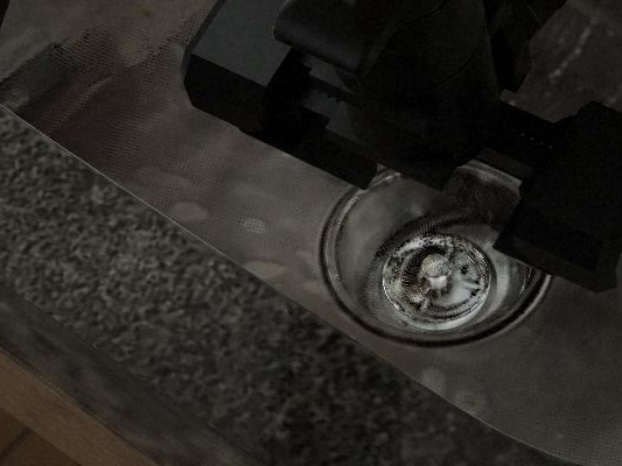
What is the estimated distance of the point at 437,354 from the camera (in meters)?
1.061

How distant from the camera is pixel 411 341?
1065 mm

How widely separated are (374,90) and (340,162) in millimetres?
130

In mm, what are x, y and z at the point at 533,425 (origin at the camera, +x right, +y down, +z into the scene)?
(86, 74, 1038)

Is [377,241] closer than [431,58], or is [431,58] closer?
[431,58]

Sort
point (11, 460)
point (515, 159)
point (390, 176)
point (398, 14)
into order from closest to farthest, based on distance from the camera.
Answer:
1. point (398, 14)
2. point (515, 159)
3. point (390, 176)
4. point (11, 460)

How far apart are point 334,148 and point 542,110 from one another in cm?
11.4

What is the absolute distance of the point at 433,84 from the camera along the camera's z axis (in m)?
0.928

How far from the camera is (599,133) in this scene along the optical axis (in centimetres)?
97.4

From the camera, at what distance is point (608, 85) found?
1124mm

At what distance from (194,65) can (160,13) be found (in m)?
0.151

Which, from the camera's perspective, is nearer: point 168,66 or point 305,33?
point 305,33

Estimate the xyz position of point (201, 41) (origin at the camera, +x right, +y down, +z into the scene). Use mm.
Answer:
(-41, -72, 1016)

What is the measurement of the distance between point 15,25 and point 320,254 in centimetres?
16.9

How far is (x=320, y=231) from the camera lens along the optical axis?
109.8cm

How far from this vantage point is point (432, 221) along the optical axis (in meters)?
1.124

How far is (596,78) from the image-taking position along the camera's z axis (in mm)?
1126
